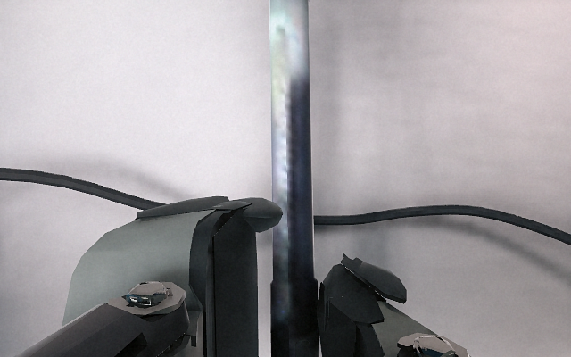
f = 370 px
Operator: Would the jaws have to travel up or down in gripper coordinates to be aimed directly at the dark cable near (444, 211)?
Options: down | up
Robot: up
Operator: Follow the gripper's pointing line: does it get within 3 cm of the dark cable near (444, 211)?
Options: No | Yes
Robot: No
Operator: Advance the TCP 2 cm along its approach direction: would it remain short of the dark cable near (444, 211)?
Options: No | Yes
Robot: Yes
